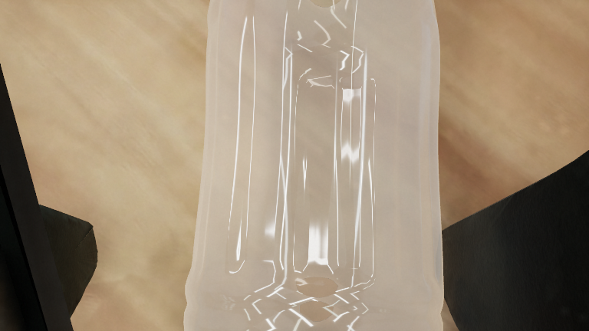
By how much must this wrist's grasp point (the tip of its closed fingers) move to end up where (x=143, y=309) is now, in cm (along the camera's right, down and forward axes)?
(-3.9, 3.1, 2.4)

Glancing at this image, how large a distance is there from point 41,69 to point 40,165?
0.035 m

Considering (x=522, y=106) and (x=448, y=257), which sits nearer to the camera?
(x=448, y=257)

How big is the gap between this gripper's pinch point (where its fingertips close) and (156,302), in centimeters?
5.2

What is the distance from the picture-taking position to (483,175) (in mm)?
155

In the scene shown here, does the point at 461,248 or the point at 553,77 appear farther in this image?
the point at 553,77

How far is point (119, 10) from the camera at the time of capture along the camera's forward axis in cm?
17.8

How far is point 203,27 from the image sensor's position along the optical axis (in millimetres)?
174

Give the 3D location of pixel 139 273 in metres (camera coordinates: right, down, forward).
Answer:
(-0.049, 0.034, 0.157)

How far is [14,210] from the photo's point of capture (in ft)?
0.106

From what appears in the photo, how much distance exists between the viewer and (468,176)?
0.511 feet

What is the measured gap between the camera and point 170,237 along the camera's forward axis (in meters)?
0.159

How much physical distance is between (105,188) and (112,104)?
1.14 inches

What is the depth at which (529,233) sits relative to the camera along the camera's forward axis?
0.084 m

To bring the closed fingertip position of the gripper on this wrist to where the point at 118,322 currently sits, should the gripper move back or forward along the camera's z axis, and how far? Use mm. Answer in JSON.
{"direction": "forward", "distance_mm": 24}

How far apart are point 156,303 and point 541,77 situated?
14.2 centimetres

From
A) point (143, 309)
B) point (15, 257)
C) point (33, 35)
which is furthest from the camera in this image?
point (33, 35)

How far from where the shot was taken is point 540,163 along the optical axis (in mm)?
155

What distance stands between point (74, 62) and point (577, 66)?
0.555ft

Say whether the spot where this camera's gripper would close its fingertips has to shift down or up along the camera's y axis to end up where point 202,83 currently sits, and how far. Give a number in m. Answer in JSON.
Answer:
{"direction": "up", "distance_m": 0.041}

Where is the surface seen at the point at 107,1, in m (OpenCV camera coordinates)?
(-0.067, -0.059, 0.179)

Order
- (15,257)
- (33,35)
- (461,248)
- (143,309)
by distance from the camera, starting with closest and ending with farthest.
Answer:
(15,257)
(461,248)
(143,309)
(33,35)

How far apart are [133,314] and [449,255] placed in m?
0.097

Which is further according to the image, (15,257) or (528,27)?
(528,27)

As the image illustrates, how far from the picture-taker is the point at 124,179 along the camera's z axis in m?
0.164

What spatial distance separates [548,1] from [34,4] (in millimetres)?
180

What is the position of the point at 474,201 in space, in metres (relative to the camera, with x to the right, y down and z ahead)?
(0.056, 0.011, 0.154)
